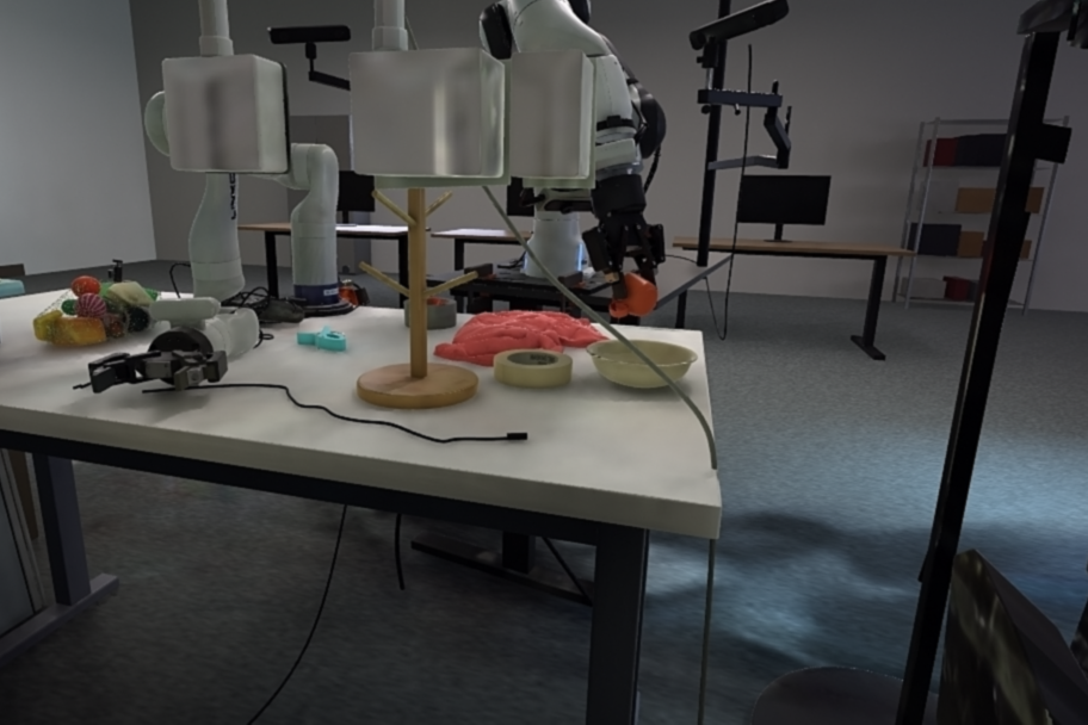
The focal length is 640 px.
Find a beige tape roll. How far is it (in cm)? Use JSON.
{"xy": [527, 376], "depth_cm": 86.6}
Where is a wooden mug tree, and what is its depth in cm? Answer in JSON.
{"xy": [462, 386], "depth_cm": 81.4}
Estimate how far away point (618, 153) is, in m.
0.833
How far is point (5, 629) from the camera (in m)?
1.527
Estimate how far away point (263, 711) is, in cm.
125.8
